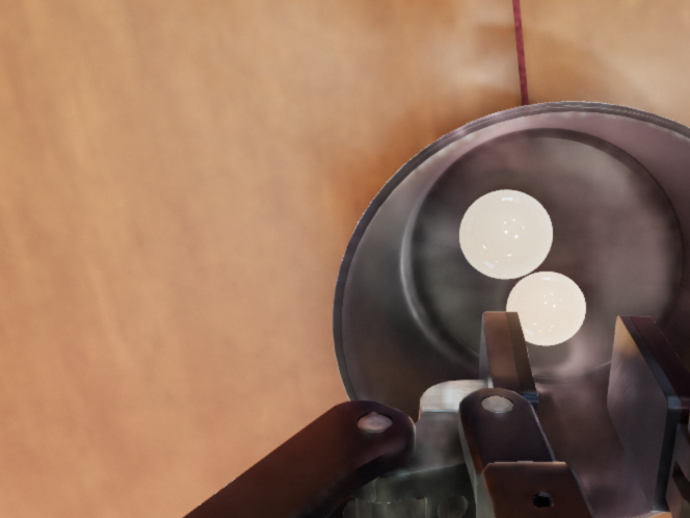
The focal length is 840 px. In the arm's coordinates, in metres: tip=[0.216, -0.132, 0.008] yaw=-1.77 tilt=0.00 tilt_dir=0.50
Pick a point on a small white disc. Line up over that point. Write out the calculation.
Small white disc: at (551, 296)
Spot straight below the gripper: (548, 324)
Gap right in the image ≈ 0.000 m
Gap up in the image ≈ 0.007 m
Image right, in the arm's axes = (cos(yaw), sin(yaw)) = (cos(-1.77), sin(-1.77)) = (-0.198, -0.980)
Image up, in the arm's axes = (-sin(yaw), cos(yaw)) = (0.980, -0.198)
Move = gap right · image right + gap up · image up = 0.000 · (-0.198, -0.980) + 0.007 · (0.980, -0.198) = (0.007, -0.001) m
New position = tip + move = (0.216, -0.132) + (0.007, -0.001) = (0.223, -0.133) m
Distance to move = √(0.007² + (-0.001)²) = 0.007 m
Lined up before the move (within 0.02 m)? 0.007 < 0.02, so yes
